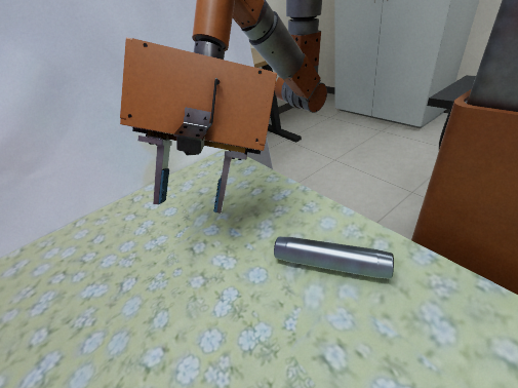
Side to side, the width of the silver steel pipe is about 3.2 centimetres.
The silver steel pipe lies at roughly 27.1 centimetres from the camera.
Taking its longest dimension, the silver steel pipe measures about 13.8 centimetres.
